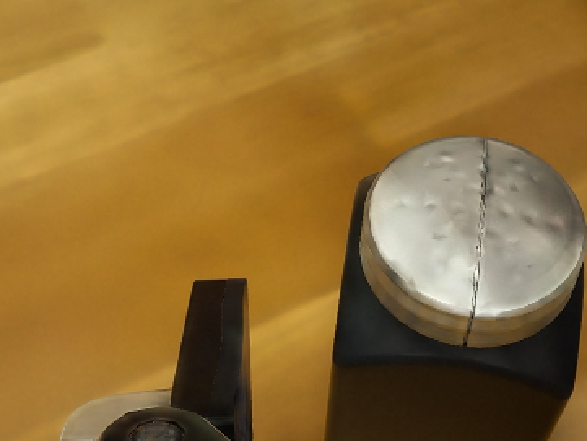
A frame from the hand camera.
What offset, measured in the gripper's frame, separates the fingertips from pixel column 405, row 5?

left by 0.3 cm, up by 1.9 cm and forward by 12.3 cm

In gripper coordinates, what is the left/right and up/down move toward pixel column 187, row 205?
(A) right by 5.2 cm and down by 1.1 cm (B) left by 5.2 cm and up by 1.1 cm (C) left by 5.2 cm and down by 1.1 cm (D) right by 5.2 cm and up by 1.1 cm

(C) left by 5.2 cm and down by 1.1 cm

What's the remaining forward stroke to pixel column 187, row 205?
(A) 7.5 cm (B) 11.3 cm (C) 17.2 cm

(A) 7.5 cm

